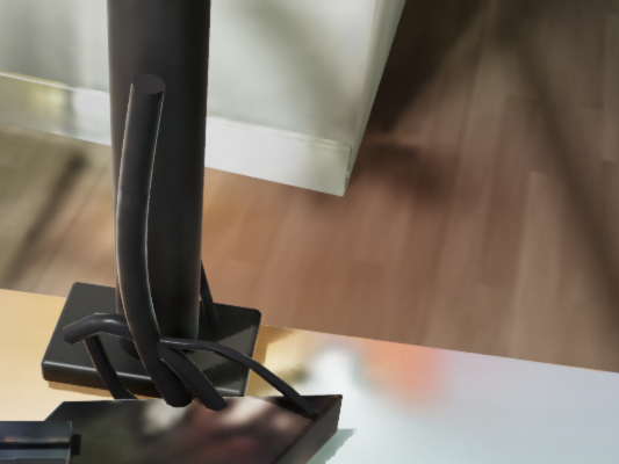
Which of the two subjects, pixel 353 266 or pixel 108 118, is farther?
pixel 108 118

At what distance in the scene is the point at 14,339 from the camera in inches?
18.46

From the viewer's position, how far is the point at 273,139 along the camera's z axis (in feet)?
6.11

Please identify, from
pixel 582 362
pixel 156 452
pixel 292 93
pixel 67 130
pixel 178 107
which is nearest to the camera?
pixel 178 107

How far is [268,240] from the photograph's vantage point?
1807 millimetres

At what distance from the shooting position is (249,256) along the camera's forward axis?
1.77m

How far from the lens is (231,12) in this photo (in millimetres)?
1742

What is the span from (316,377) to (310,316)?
1.22 meters

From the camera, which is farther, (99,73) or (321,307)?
(99,73)

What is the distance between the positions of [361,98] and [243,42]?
0.692 ft

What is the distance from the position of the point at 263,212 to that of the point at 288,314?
23.5 cm

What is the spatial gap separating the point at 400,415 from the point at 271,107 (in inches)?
55.63

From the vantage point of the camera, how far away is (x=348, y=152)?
6.060 ft

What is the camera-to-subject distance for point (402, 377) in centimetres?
47.4

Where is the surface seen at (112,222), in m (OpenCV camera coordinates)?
(-0.316, -0.016, 1.802)

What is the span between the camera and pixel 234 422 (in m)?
0.41

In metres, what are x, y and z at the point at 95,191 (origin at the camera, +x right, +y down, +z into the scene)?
(-0.352, -0.066, 1.853)
